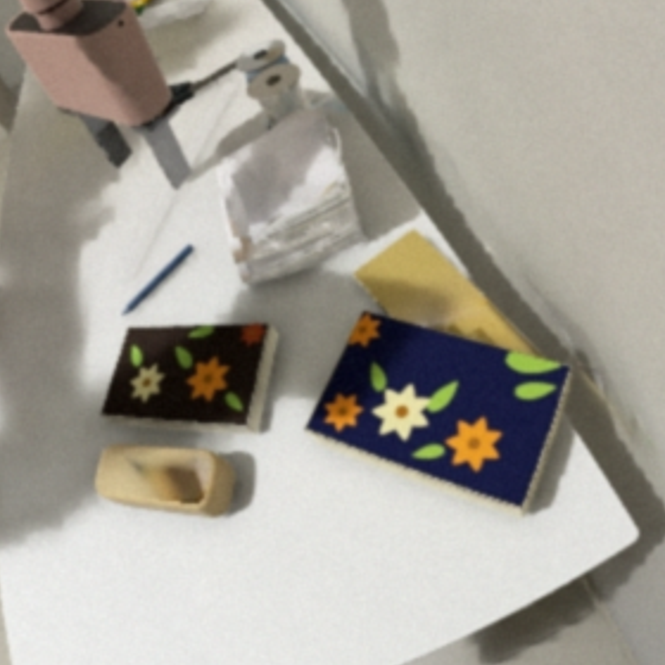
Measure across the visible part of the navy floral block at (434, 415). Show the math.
Physical size ≈ 10.2 cm
Endpoints: (413, 479), (460, 337)
Size in pixels = √((460 - 413)² + (479 - 337)²) = 150 px
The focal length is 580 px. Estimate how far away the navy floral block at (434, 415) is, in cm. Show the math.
Distance from the camera = focal length × physical size / size in pixels = 580 × 10.2 / 150 = 39.4 cm
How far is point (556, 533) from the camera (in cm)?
32.8
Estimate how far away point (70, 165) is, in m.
0.744
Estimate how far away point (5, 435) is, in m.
0.503
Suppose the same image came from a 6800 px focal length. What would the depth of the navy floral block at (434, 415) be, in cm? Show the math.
Distance from the camera = focal length × physical size / size in pixels = 6800 × 10.2 / 150 = 462.4 cm
